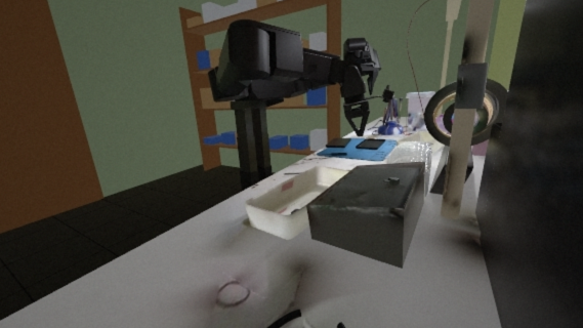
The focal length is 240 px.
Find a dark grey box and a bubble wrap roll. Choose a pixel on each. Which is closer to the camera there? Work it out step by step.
Dark grey box: pixel (347, 210), depth ≈ 28.8 cm
Bubble wrap roll: pixel (416, 153), depth ≈ 50.3 cm
Depths: 28.8 < 50.3
Closer: dark grey box
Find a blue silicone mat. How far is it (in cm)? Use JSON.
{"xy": [379, 154], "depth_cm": 73.1}
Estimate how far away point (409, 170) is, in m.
0.39
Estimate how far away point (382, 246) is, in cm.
27.5
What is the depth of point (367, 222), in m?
0.28
